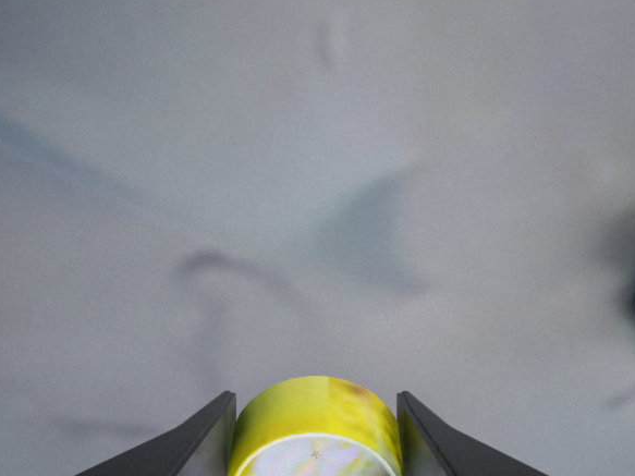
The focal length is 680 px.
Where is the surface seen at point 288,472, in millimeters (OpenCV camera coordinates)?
(-7, 53, 154)

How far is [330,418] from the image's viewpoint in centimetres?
13.4

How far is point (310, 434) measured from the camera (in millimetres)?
132

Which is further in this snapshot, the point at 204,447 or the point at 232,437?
the point at 232,437

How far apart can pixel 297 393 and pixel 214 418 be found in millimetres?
19

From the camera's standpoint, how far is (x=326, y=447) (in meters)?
0.151

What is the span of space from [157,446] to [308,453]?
4.7cm

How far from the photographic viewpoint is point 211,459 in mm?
126

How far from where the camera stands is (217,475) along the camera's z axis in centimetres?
13.0

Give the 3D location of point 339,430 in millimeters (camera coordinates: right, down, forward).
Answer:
(4, 37, 132)

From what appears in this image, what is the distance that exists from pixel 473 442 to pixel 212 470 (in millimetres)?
48

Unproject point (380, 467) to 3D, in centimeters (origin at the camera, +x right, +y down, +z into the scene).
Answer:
(1.4, 5.1, 15.3)

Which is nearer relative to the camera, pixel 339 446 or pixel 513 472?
pixel 513 472

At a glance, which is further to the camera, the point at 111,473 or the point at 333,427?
the point at 333,427

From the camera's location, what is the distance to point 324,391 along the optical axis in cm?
14.2

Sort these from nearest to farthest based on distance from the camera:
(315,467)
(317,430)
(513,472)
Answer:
1. (513,472)
2. (317,430)
3. (315,467)

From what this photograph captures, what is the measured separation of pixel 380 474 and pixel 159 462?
6.4 centimetres

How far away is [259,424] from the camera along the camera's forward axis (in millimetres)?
138

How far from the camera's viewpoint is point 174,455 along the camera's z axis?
11.0cm

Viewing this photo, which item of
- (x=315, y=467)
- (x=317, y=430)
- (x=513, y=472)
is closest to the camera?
(x=513, y=472)

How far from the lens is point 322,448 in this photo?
152 millimetres
